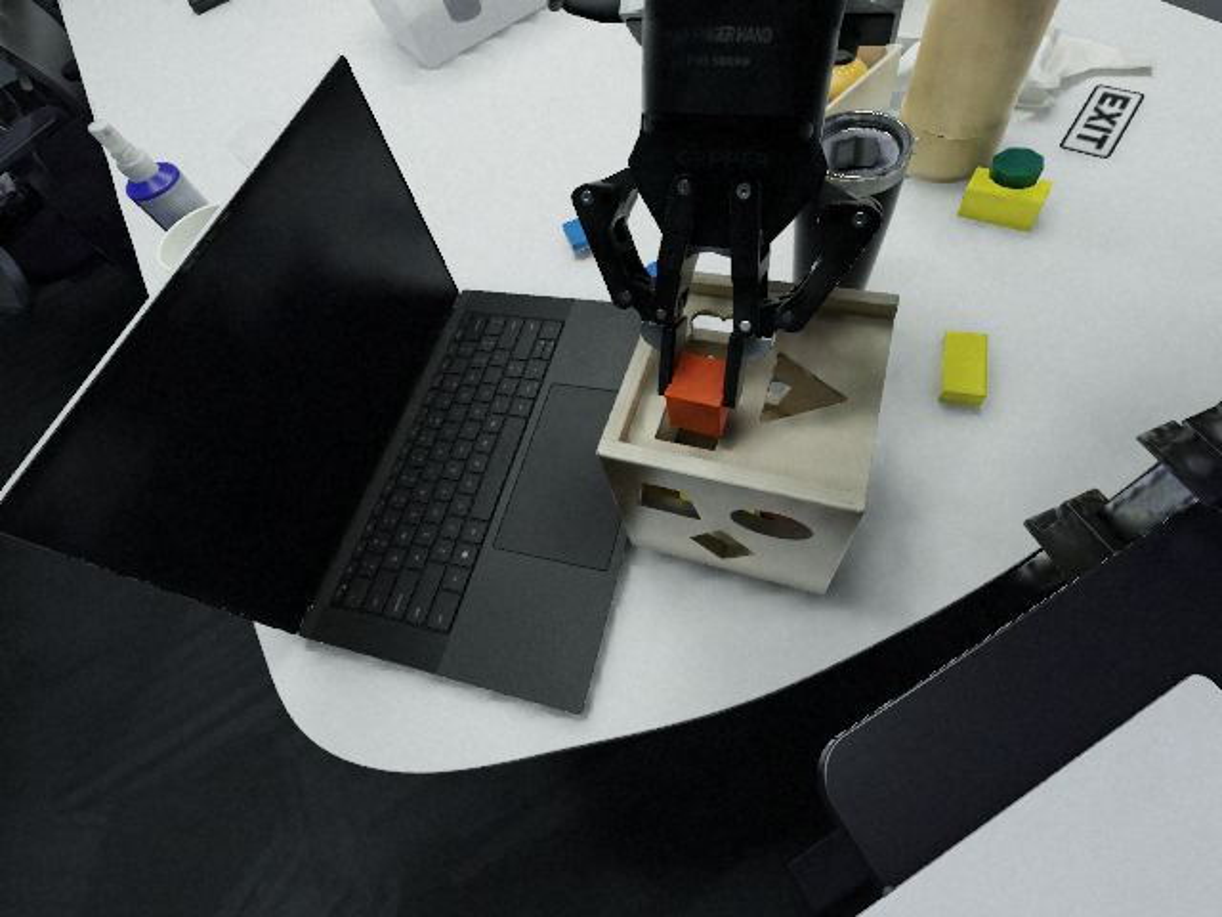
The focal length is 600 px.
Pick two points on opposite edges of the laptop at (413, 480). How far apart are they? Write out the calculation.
True size ≈ 32.8 cm
Edge pixels: (159, 284), (604, 627)
Size in pixels = √((604 - 159)² + (627 - 284)²) = 562 px
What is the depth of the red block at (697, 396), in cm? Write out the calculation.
True size ≈ 3.9 cm
Edge pixels: (690, 429), (707, 357)
Size in pixels = √((707 - 690)² + (429 - 357)²) = 74 px
Depth = focal length · true size / size in pixels = 600 · 3.9 / 74 = 31.6 cm
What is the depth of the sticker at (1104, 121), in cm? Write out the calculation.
True size ≈ 4.5 cm
Edge pixels: (1082, 108), (1123, 133)
Size in pixels = √((1123 - 1082)² + (133 - 108)²) = 48 px
Depth = focal length · true size / size in pixels = 600 · 4.5 / 48 = 56.2 cm
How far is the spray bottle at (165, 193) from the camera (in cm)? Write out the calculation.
True size ≈ 5.0 cm
Edge pixels: (145, 213), (184, 177)
Size in pixels = √((184 - 145)² + (213 - 177)²) = 53 px
Depth = focal length · true size / size in pixels = 600 · 5.0 / 53 = 56.6 cm
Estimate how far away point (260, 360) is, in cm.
37.6
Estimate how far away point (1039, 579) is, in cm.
36.8
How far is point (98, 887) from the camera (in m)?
1.06
